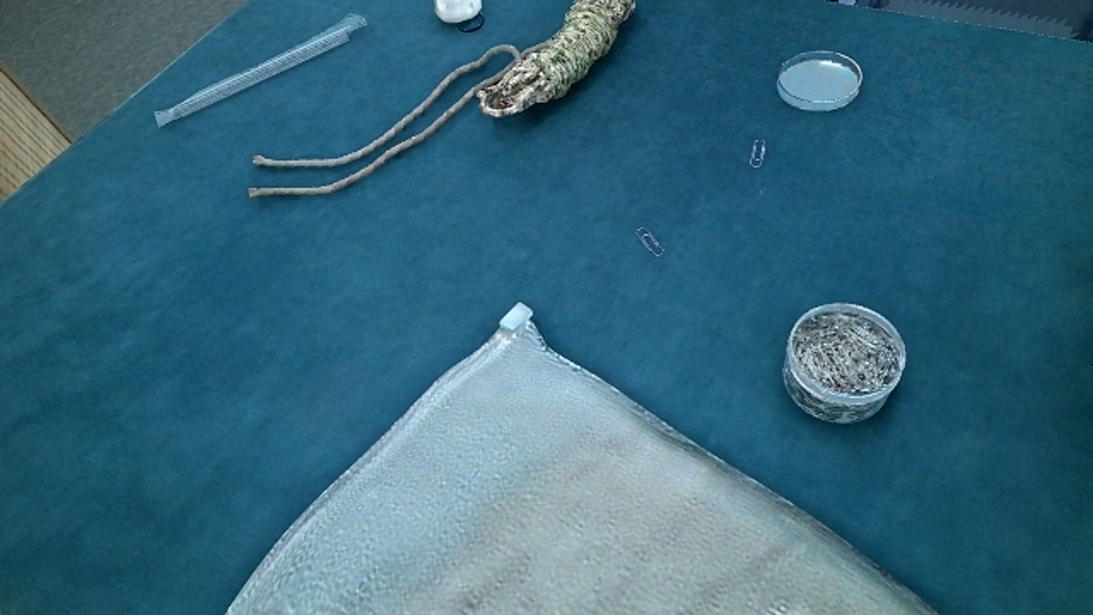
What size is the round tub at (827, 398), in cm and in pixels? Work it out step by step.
Real size ≈ 6.5 cm
Edges: (821, 416), (864, 307)
Size in the image = √((864 − 821)² + (416 − 307)²) = 117 px
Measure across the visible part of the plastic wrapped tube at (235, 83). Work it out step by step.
Real size ≈ 22.1 cm
Edges: (157, 123), (365, 19)
Size in the image = √((365 − 157)² + (123 − 19)²) = 233 px
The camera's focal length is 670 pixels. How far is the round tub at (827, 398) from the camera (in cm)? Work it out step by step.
Distance from the camera = focal length × real size ÷ size in the image = 670 × 6.5 ÷ 117 = 37.2 cm
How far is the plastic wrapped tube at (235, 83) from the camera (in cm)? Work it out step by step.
Distance from the camera = focal length × real size ÷ size in the image = 670 × 22.1 ÷ 233 = 63.5 cm
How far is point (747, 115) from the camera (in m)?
0.518
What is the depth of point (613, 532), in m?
0.327
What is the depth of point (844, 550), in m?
0.323
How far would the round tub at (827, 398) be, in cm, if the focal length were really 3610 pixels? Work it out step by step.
Distance from the camera = focal length × real size ÷ size in the image = 3610 × 6.5 ÷ 117 = 200.6 cm
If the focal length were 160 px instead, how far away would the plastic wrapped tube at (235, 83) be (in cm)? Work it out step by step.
Distance from the camera = focal length × real size ÷ size in the image = 160 × 22.1 ÷ 233 = 15.2 cm
